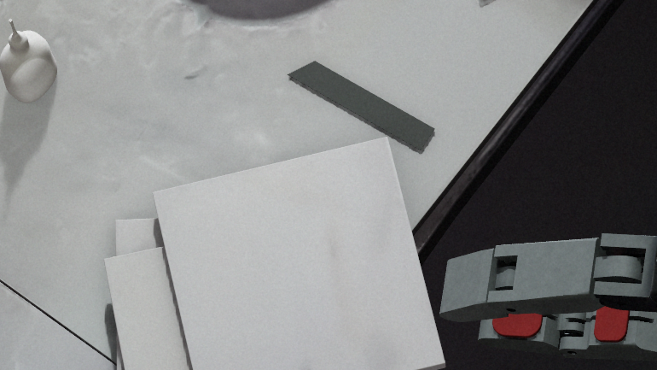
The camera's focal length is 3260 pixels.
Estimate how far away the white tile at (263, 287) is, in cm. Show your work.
True size ≈ 15.0 cm
Opposite edges: (179, 308), (417, 251)
Size in the image = √((417 - 179)² + (308 - 251)²) = 245 px
Distance = focal length × true size / size in the image = 3260 × 15.0 / 245 = 199.6 cm
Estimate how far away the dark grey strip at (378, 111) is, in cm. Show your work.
True size ≈ 9.5 cm
Opposite edges: (300, 67), (427, 139)
Size in the image = √((427 - 300)² + (139 - 67)²) = 146 px
Distance = focal length × true size / size in the image = 3260 × 9.5 / 146 = 212.1 cm
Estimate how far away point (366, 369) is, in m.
1.975
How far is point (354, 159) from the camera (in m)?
2.019
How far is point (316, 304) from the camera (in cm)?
199.0
